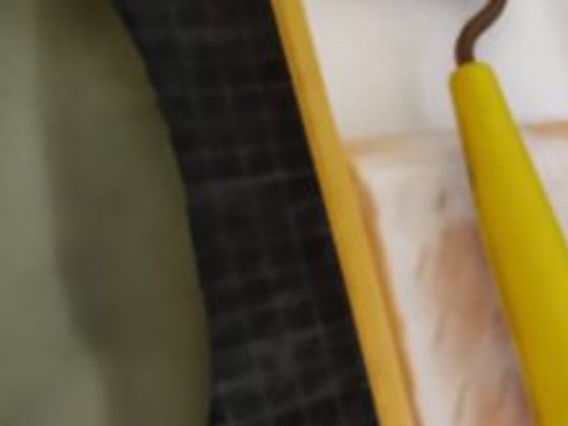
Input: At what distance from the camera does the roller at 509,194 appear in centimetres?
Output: ~15.7 centimeters
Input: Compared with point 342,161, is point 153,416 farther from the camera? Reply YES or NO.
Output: YES
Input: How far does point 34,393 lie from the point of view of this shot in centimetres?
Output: ~16.2 centimeters
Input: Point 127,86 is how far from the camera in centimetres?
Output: ~20.0 centimeters
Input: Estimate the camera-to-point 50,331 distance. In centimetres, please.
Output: ~17.0 centimeters
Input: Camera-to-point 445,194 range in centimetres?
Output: ~17.7 centimeters
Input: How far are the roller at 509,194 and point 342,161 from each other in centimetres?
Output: ~4.9 centimeters
